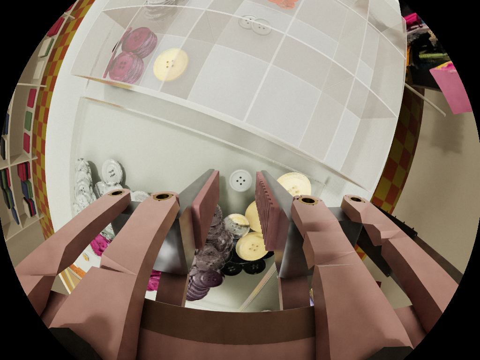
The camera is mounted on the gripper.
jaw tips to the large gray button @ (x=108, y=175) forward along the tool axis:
0.5 in
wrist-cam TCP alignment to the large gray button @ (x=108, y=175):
left: 4.7 in and up: 0.2 in
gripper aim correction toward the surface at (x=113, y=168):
left: 4.4 in and up: 0.4 in
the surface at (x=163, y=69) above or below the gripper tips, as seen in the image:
above
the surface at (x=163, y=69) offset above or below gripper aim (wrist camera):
up: 3.5 in
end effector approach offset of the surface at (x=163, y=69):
0.6 in
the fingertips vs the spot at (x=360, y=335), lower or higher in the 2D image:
higher
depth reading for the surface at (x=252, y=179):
4.9 in
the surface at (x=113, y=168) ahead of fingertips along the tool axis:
0.5 in
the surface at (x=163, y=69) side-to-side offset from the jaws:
left: 2.2 in
